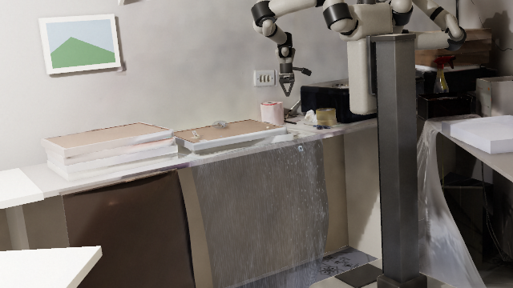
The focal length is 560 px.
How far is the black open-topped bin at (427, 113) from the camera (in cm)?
267.6
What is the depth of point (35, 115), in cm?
224.9
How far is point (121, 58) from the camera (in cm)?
240.2
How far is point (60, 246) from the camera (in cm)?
238.7
